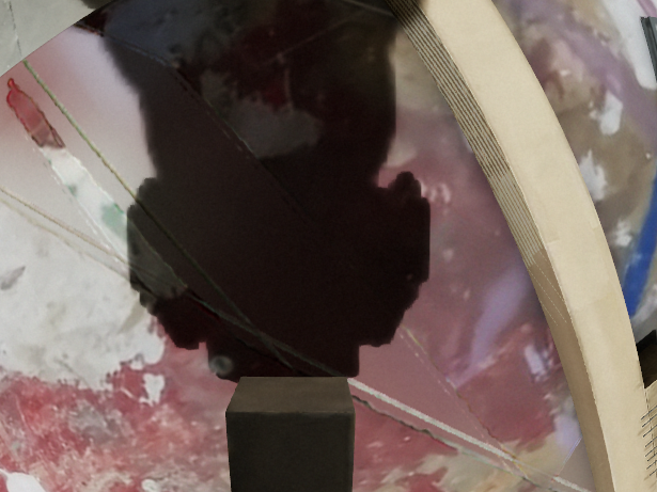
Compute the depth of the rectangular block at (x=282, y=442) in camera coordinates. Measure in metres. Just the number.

0.071

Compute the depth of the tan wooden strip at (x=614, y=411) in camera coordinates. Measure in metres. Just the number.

0.137

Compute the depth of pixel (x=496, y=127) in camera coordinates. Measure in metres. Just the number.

0.124

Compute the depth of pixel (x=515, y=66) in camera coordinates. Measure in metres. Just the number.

0.123

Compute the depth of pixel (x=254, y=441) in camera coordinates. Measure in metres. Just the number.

0.071

